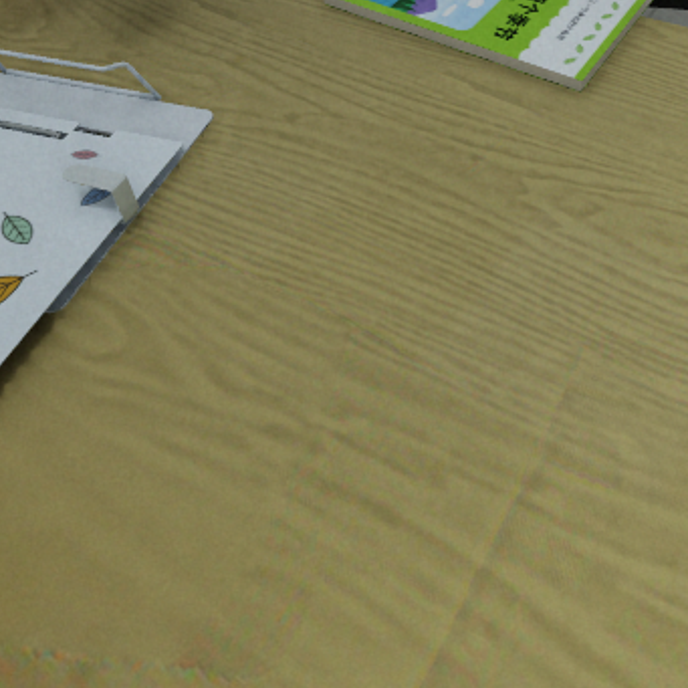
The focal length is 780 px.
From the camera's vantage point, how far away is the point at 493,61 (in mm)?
493

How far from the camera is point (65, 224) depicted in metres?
0.448

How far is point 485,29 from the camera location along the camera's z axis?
0.500 m

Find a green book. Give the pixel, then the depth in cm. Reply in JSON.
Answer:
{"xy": [531, 23], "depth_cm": 49.7}

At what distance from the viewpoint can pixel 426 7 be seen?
20.58 inches

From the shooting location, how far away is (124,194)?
437 millimetres

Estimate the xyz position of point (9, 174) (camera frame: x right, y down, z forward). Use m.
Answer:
(-0.191, -0.105, 0.479)

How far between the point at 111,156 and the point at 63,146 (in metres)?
0.034

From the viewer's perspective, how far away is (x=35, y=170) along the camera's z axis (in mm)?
479

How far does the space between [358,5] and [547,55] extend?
148 millimetres

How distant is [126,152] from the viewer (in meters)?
0.479

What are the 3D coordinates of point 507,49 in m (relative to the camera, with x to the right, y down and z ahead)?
(0.109, -0.198, 0.484)

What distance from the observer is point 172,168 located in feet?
1.555
